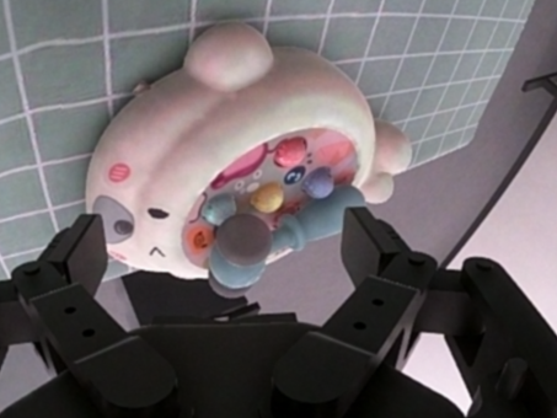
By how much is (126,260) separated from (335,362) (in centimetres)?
24.8

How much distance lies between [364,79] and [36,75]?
24.1 centimetres

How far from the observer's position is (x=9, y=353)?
1.489 feet

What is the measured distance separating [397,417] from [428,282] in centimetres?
4.3

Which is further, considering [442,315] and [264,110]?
[264,110]

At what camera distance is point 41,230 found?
259 millimetres

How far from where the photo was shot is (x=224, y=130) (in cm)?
22.3

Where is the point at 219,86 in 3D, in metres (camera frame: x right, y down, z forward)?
(-0.031, -0.065, 0.219)

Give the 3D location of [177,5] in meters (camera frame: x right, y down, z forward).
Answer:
(-0.050, -0.104, 0.196)

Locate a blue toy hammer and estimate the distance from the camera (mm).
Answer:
[225, 272], 259 mm

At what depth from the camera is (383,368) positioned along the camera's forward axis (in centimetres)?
7.5

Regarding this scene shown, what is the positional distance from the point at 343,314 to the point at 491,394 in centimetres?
3.6

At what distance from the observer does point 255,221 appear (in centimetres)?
25.1

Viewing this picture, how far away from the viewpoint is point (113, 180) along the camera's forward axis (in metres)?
0.227

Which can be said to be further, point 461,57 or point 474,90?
point 474,90

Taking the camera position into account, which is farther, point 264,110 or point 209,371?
point 264,110

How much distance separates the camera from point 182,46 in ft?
0.711

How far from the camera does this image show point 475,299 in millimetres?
97
